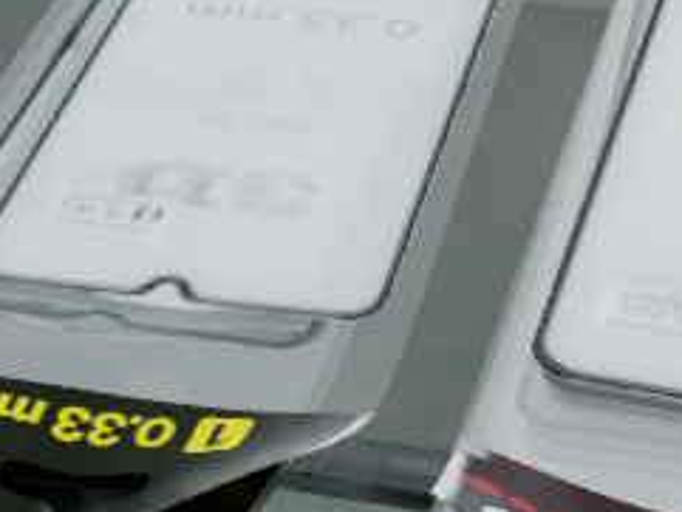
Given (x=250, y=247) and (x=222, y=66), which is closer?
(x=250, y=247)

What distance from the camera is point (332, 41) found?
0.460 metres

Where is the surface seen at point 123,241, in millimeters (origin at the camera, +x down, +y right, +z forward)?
(-2, -36, 407)

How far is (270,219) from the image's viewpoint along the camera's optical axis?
1.351ft

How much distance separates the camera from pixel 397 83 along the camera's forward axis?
1.467 ft

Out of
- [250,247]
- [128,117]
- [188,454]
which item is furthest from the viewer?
[128,117]

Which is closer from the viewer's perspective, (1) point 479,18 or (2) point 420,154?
(2) point 420,154

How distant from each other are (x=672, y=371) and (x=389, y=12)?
14.0 cm

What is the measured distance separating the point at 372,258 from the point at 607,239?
1.73 inches

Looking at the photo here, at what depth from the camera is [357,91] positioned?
445 mm

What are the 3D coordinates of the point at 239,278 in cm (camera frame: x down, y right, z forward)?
(0.4, -1.6, 39.8)

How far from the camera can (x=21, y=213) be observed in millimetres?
415

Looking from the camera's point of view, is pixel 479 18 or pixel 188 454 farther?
pixel 479 18

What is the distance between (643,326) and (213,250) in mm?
81

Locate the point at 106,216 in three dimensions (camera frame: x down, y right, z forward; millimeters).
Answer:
(-7, -39, 413)

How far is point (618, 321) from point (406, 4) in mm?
129

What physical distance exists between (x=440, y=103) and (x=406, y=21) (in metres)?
0.030

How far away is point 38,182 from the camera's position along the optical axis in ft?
1.386

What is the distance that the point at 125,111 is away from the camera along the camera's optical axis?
0.441 meters

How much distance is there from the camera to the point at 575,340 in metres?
0.355

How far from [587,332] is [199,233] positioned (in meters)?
0.080

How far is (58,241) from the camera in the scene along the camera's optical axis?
0.407m

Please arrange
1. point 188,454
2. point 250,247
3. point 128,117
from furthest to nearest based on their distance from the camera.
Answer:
point 128,117
point 250,247
point 188,454
